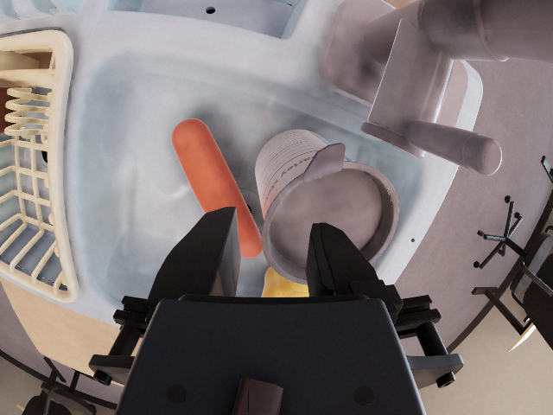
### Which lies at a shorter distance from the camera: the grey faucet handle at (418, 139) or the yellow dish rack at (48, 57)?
The grey faucet handle.

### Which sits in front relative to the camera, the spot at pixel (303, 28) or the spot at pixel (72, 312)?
The spot at pixel (303, 28).

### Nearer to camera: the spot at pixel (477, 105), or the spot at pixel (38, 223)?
The spot at pixel (477, 105).

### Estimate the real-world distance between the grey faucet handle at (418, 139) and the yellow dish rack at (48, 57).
0.214 m.

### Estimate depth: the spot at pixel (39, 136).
0.128 m.

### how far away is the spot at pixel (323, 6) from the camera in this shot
0.085 m.

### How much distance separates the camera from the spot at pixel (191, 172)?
0.140 m.

